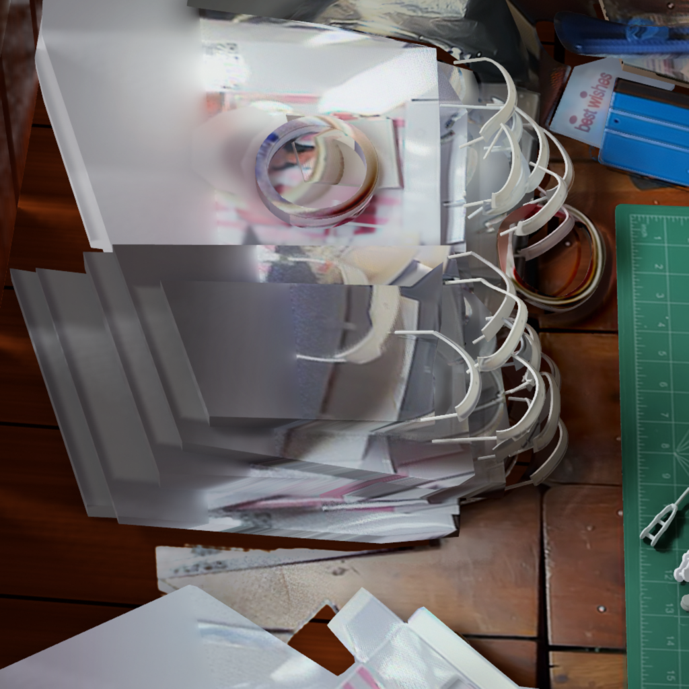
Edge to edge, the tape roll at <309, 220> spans 0.09 m.
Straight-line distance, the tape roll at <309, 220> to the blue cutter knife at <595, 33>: 0.30 m.
